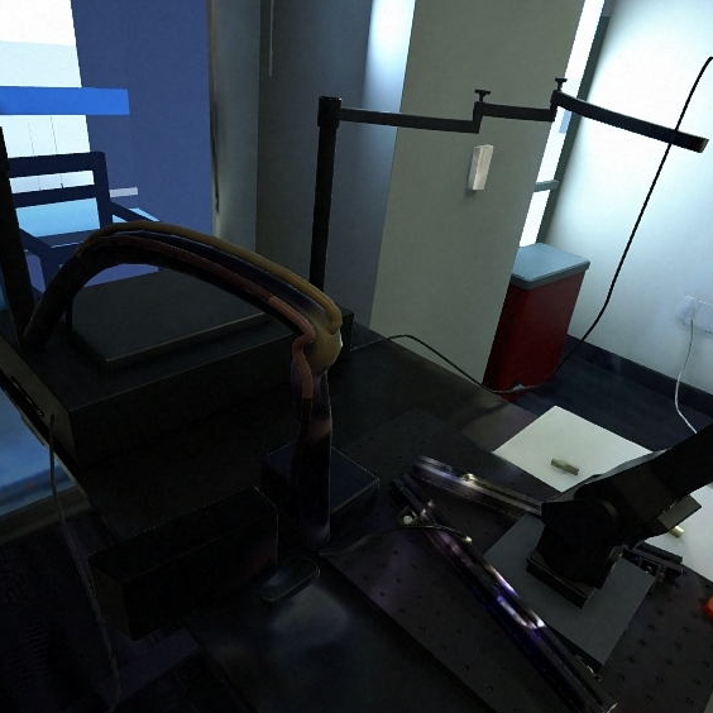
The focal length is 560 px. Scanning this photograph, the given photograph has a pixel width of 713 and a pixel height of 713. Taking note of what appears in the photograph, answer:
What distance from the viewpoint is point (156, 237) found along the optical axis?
500mm

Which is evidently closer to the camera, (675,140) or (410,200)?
(675,140)

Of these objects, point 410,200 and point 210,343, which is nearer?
point 210,343

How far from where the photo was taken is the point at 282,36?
4.779 ft

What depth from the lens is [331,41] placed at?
1343 mm

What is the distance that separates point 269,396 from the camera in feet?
2.841

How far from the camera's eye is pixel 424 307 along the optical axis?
1.660 metres

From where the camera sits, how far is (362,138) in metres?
1.355

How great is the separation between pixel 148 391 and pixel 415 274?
38.92 inches

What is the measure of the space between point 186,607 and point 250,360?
382 millimetres

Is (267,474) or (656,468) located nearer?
(656,468)

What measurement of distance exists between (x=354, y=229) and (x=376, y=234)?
0.077 metres

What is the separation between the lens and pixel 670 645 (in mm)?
540

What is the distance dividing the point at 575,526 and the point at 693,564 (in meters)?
0.248

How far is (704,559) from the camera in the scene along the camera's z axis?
649mm

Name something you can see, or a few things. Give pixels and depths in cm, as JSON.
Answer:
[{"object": "control box", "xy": [163, 382], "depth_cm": 72.3}, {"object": "bundled cords", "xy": [106, 239], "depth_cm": 50.9}, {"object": "black rectangular box", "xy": [162, 572], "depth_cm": 47.8}]

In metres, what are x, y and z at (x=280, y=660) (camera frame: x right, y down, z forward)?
(-0.070, 0.279, 0.499)

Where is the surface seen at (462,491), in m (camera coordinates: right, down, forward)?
(0.130, 0.167, 0.684)
